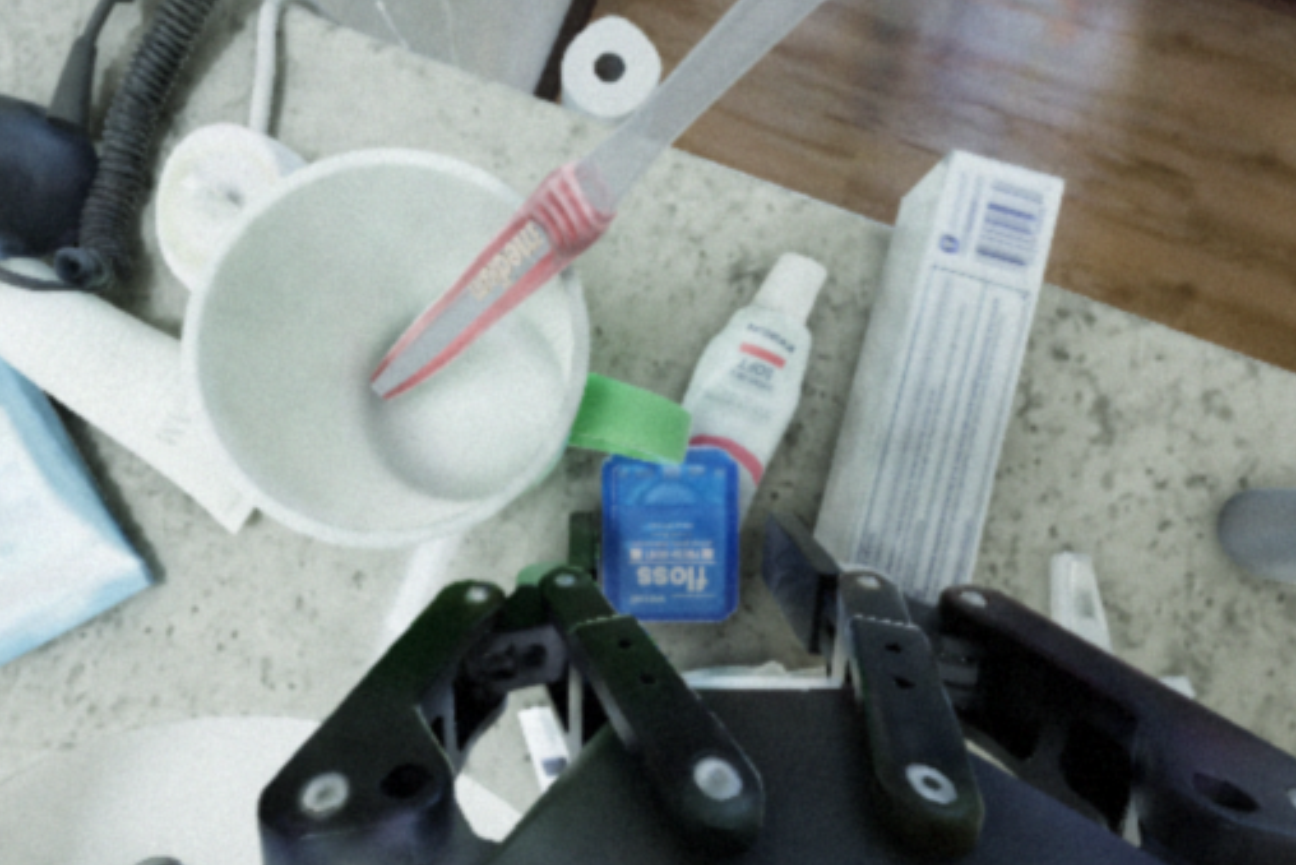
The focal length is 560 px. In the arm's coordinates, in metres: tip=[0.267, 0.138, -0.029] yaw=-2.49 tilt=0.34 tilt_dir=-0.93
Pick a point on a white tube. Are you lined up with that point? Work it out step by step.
White tube: pixel (24, 327)
Spot straight below the gripper: (670, 534)
Error right in the picture ~ -0.191 m
Error up in the picture ~ 0.059 m
Picture right, in the arm's axes = (cos(yaw), sin(yaw)) = (cos(-2.49), sin(-2.49)) = (-0.795, -0.606)
Picture up, in the arm's axes = (-sin(yaw), cos(yaw)) = (0.606, -0.795)
Move = error right * picture right + error up * picture up = -0.191 * (-0.795, -0.606) + 0.059 * (0.606, -0.795) = (0.188, 0.069) m
New position = tip + move = (0.267, 0.138) + (0.188, 0.069) = (0.455, 0.207) m
Distance to move = sqrt(0.188**2 + 0.069**2) = 0.200 m
Lined up (within 0.02 m)? 0.200 >= 0.02, so no
